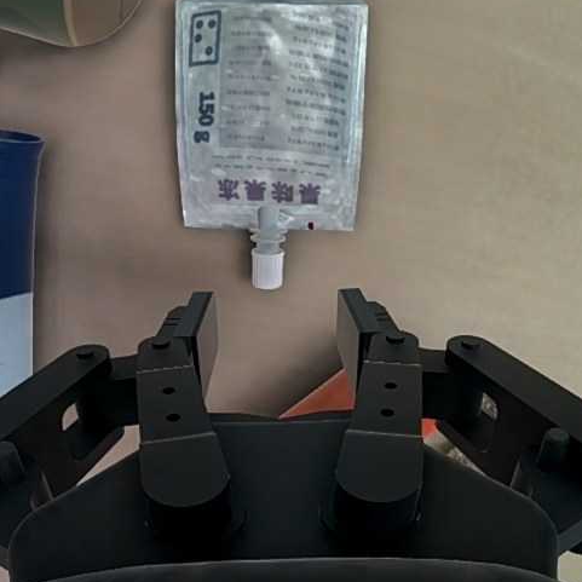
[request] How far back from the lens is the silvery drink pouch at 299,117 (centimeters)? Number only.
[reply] 18.7
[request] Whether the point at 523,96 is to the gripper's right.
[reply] yes
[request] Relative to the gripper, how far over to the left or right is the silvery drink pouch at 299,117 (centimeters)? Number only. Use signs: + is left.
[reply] -0.9
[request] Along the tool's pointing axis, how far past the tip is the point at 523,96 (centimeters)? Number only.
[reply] 7.4
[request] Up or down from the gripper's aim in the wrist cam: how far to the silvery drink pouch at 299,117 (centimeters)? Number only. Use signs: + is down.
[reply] -6.7
